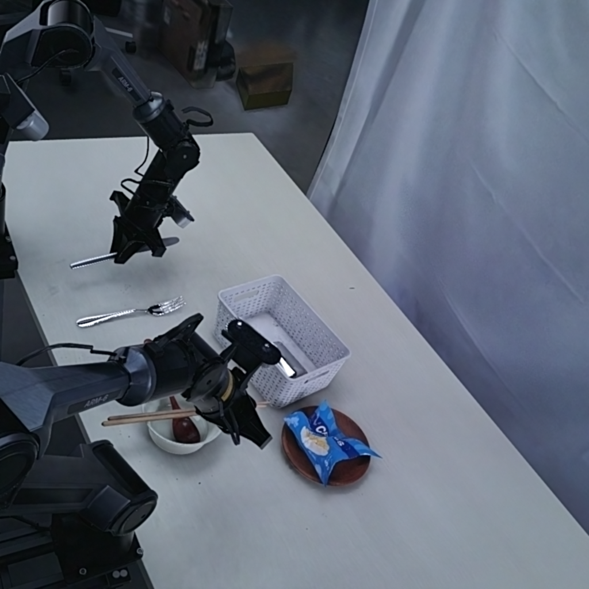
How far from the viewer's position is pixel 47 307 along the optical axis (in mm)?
1165

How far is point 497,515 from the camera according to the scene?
44.61 inches

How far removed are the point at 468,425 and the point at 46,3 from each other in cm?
97.3

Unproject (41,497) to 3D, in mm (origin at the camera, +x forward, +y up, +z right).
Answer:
(628, -184, -230)

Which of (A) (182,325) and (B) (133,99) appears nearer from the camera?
(A) (182,325)

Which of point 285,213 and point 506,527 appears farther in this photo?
point 285,213

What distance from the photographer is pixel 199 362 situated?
27.59 inches

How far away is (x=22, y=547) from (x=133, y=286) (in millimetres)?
515

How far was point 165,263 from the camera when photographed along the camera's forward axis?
1333 millimetres

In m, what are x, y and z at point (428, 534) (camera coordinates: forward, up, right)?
(1.065, -0.369, 0.205)

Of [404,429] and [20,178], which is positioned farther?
[20,178]

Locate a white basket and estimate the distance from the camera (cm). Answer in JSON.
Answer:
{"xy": [271, 332], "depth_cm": 128.1}

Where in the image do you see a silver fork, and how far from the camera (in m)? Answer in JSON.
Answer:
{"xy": [152, 309], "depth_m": 1.232}

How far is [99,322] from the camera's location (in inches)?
46.29

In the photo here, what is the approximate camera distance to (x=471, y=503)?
1.13 meters

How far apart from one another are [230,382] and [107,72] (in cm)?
51.3

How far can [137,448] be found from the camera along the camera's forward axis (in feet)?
3.35

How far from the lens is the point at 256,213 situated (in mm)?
1543

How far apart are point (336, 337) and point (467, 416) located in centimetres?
30.1
